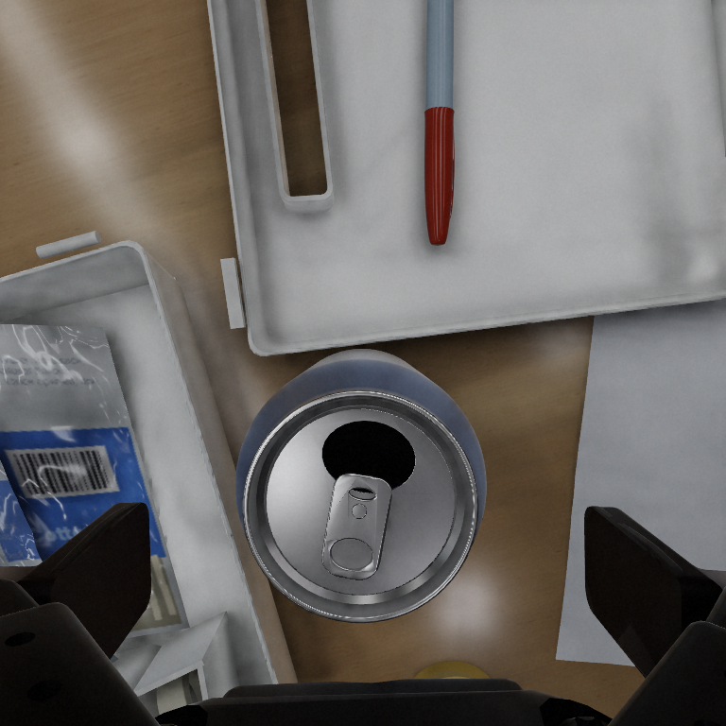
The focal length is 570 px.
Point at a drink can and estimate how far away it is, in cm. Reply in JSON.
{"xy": [377, 440], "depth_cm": 13.5}
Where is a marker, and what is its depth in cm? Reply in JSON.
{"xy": [436, 25], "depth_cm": 22.8}
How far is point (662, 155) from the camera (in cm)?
24.1
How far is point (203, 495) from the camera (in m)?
0.25
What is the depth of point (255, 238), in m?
0.24
